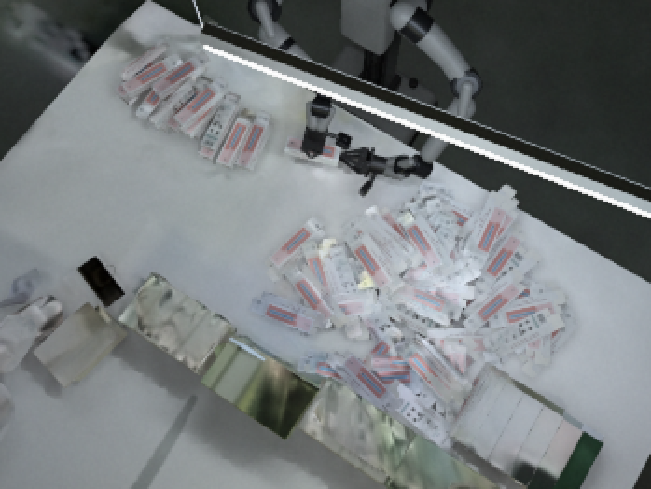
The surface at (457, 109) and the surface at (329, 152) sit about 0.4 m from each other.
The range from the camera to the heaped flat carton @ (525, 329) is 2.2 m.
The surface at (271, 21) appears at a camera distance of 2.0 m.
From the lens, the surface at (329, 152) is about 2.2 m away.
The camera is separated from the surface at (349, 402) by 2.0 m.
